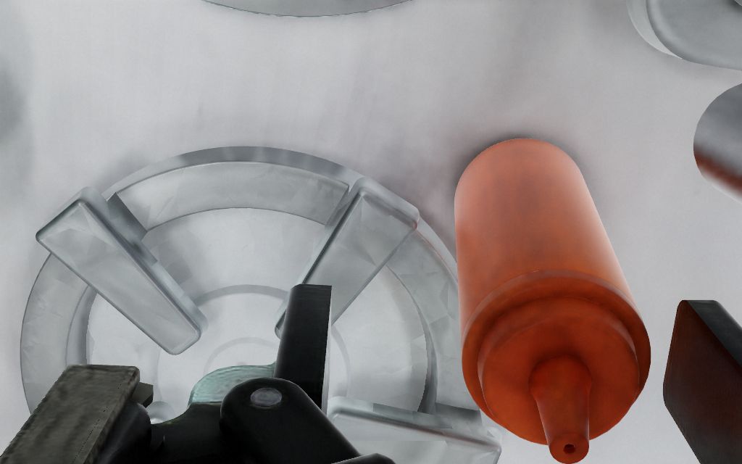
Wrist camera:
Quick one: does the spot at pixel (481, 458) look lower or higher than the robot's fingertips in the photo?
In the photo, the spot at pixel (481, 458) appears lower than the robot's fingertips.
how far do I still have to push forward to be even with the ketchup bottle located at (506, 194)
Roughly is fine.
Roughly 4 centimetres.
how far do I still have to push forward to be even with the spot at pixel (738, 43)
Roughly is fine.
Roughly 6 centimetres.
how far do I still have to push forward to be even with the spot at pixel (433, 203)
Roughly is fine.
Roughly 8 centimetres.
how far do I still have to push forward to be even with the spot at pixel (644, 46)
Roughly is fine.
Roughly 8 centimetres.
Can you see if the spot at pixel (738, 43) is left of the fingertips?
no
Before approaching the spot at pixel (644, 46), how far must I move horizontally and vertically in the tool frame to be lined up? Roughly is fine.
It's 5 centimetres to the right and 4 centimetres up in the gripper's frame.
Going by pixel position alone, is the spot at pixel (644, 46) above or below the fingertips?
The spot at pixel (644, 46) appears above the fingertips in the shot.
